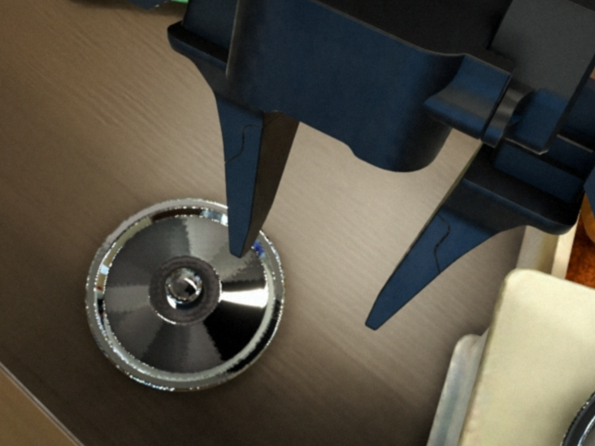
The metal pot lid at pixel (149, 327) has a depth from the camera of 44.5 centimetres.
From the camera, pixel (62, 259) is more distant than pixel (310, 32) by 29.0 centimetres.
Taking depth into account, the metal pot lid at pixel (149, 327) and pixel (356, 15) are 30.5 centimetres apart.
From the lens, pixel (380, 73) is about 16.9 centimetres away.
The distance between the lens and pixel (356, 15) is 16.4 centimetres.
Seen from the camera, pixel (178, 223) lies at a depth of 46.6 centimetres.
